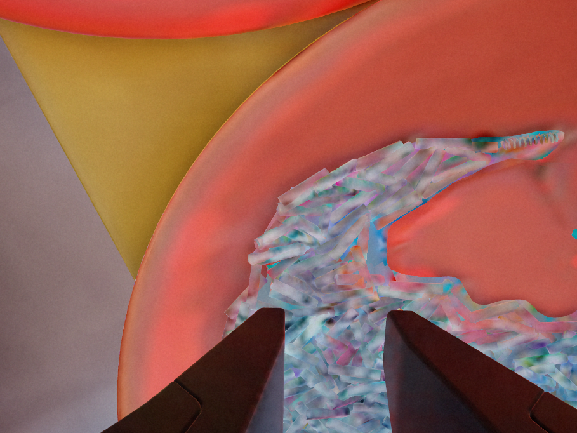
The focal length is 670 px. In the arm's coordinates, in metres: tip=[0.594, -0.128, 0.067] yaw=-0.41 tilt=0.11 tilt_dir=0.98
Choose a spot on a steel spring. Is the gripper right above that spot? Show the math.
Steel spring: pixel (506, 146)
Where the gripper would land: (316, 260)
Offset right in the image: about 0.043 m
Offset up in the image: about 0.027 m
Image right, in the arm's axes = (cos(yaw), sin(yaw)) = (cos(-0.41), sin(-0.41)) = (0.917, -0.399)
Image up, in the arm's axes = (-sin(yaw), cos(yaw)) = (0.399, 0.917)
Move = offset right * image right + offset up * image up = 0.043 * (0.917, -0.399) + 0.027 * (0.399, 0.917) = (0.050, 0.008) m
New position = tip + move = (0.594, -0.128) + (0.050, 0.008) = (0.644, -0.120) m
Length of the move = sqrt(0.050^2 + 0.008^2) = 0.051 m
Lined up (within 0.02 m)? 0.051 >= 0.02, so no
